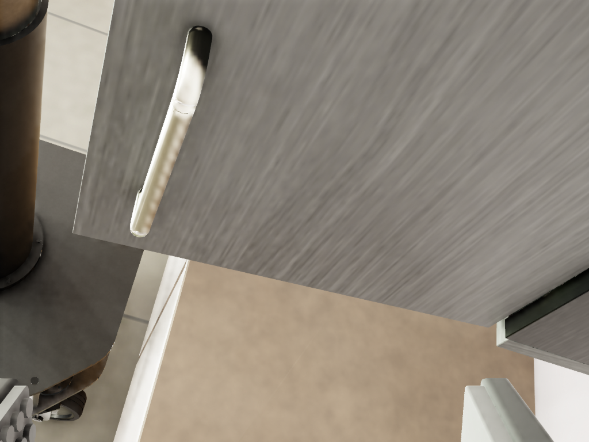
Guess how far the spot at (x=350, y=321) is from the lens.
A) 3270 mm
B) 1710 mm
C) 6251 mm
D) 895 mm
-> D)
From this vantage point, how far off is the spot at (x=362, y=251)?
A) 425 mm
B) 608 mm
-> A)
Is the spot at (x=409, y=364) more remote from the camera than the spot at (x=518, y=294)?
A) Yes
B) No
-> A)
Work out how far the spot at (x=260, y=302) is from the camera's viewpoint.
A) 864 mm
B) 1556 mm
C) 2802 mm
-> A)
what is distance between the spot at (x=362, y=251) and the spot at (x=409, y=364)
A) 508 mm
B) 265 mm
-> A)
